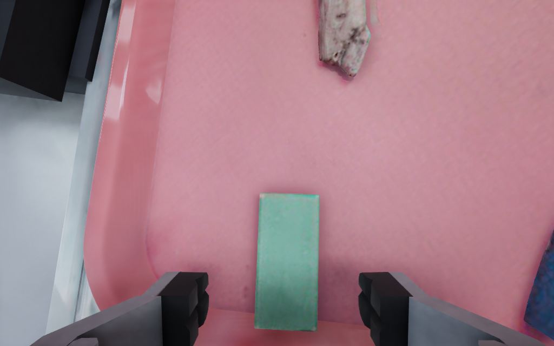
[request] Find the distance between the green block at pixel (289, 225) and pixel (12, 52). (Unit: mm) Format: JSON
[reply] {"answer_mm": 145}
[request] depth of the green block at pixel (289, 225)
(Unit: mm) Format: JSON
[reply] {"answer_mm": 101}
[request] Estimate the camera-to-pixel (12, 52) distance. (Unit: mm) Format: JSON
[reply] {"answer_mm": 95}
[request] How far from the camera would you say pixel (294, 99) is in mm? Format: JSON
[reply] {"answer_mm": 120}
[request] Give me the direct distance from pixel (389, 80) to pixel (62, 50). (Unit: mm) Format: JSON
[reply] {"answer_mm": 177}
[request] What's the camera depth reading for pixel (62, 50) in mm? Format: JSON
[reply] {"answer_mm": 114}
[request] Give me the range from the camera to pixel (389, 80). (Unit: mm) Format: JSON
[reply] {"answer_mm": 120}
